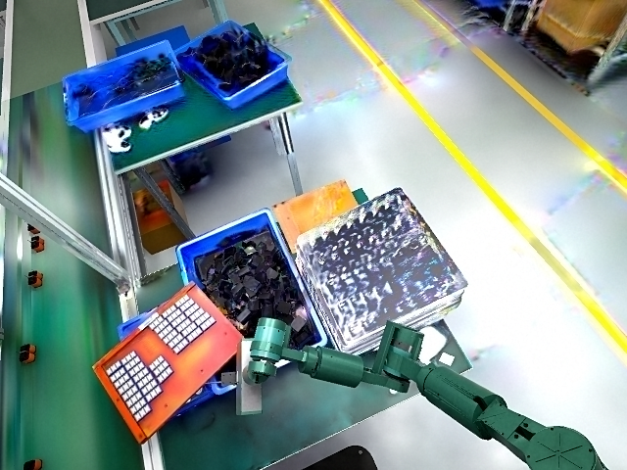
proximity winner the clear plastic tray @ (330, 315) vs the large blue bin @ (225, 235): The clear plastic tray
the white work glove @ (110, 132) depth estimate: 171.8 centimeters
range the clear plastic tray @ (330, 315) to the white work glove @ (110, 132): 139.4 centimeters
camera range to the orange tray @ (195, 361): 101.4 centimeters
direct distance the orange tray @ (195, 361)–the large blue bin @ (225, 235): 45.6 centimeters
range to the spot at pixel (288, 432): 104.3 centimeters
depth to the spot at pixel (212, 102): 177.9 centimeters
